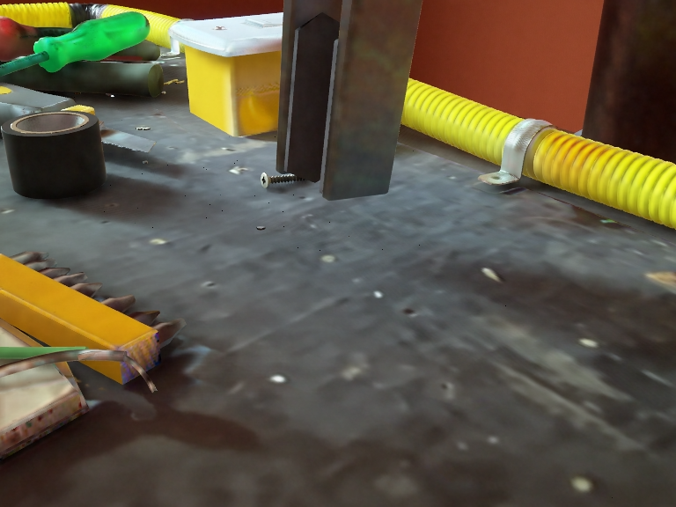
Prompt: What's the camera's distance to the green screwdriver seen at (83, 47)?
Response: 45.7 cm.

Prompt: Give me the depth of the black tape roll seen at (71, 140).
Response: 30.5 cm.

Prompt: Estimate how far from the lens the yellow conduit seen at (452, 127) is.
Response: 35.6 cm.

Prompt: Depth reading at the spot at pixel (465, 275)?
Response: 25.5 cm.

Prompt: what depth is the spot at pixel (6, 50) at
Response: 45.3 cm.

Prompt: distance from camera to the spot at pixel (277, 488)?
Response: 16.4 cm.

